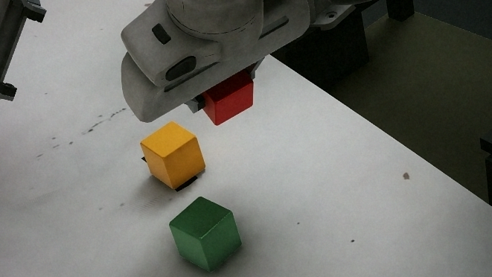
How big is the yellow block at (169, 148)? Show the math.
True size ≈ 6.5 cm
Endpoints: (157, 130), (189, 178)
Size in the image = √((189 - 157)² + (178 - 130)²) = 58 px
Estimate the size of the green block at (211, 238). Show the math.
True size ≈ 6.5 cm
Endpoints: (183, 209), (228, 257)
Size in the image = √((228 - 183)² + (257 - 209)²) = 66 px
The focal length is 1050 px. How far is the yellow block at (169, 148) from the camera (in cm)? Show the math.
Depth = focal length × true size / size in the image = 1050 × 6.5 / 58 = 117.7 cm
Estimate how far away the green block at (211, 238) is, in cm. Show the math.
Depth = focal length × true size / size in the image = 1050 × 6.5 / 66 = 103.4 cm
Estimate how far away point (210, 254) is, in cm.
102.9
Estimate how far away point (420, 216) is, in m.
1.031
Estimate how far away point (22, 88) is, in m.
1.386
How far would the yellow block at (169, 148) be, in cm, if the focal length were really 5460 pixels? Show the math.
Depth = focal length × true size / size in the image = 5460 × 6.5 / 58 = 611.9 cm
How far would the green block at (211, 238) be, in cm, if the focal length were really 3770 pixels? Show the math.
Depth = focal length × true size / size in the image = 3770 × 6.5 / 66 = 371.3 cm
